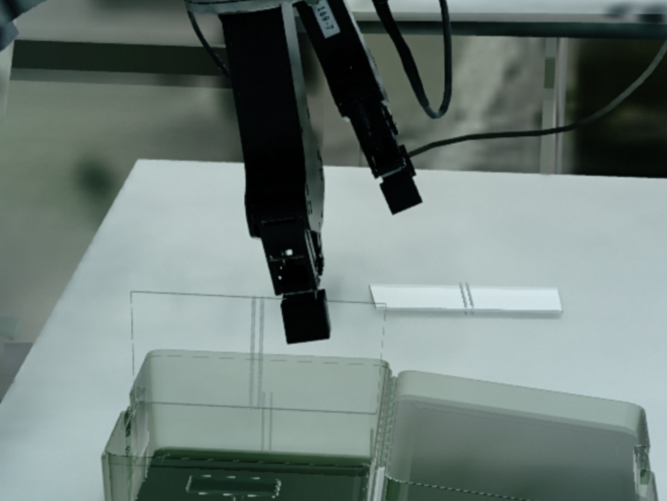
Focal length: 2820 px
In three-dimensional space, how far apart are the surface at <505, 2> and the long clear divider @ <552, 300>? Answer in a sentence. I get 0.44 m.
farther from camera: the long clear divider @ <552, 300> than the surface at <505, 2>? No
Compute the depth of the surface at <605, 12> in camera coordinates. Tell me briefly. Roughly 1.94 m.
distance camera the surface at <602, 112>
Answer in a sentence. The depth is 2.02 m.
